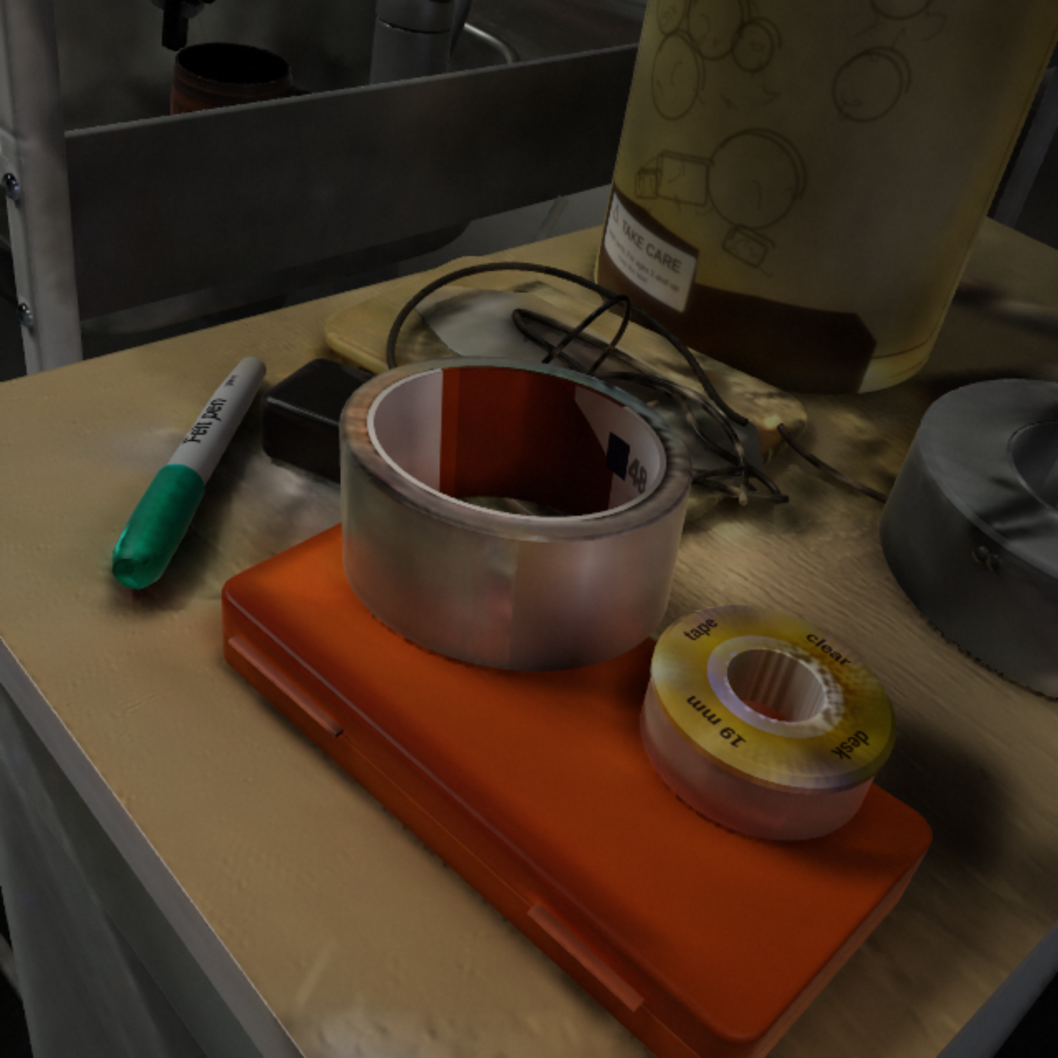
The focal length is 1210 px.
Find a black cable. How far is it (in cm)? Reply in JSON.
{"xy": [777, 498], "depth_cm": 46.7}
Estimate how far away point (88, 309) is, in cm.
57.5
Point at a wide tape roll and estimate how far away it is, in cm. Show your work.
Location: (533, 619)
Opposite edges: (340, 481), (679, 546)
Apparent size = √((679 - 340)² + (546 - 481)²) = 345 px
Real size ≈ 9.9 cm
Distance = focal length · real size / apparent size = 1210 · 9.9 / 345 = 34.7 cm
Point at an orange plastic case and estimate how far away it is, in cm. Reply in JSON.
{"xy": [734, 972], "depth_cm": 28.4}
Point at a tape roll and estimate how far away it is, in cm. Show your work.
Location: (716, 696)
Opposite edges: (651, 666), (874, 777)
Apparent size = √((874 - 651)² + (777 - 666)²) = 249 px
Real size ≈ 6.3 cm
Distance = focal length · real size / apparent size = 1210 · 6.3 / 249 = 30.6 cm
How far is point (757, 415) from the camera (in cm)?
52.0
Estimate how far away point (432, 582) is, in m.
0.335
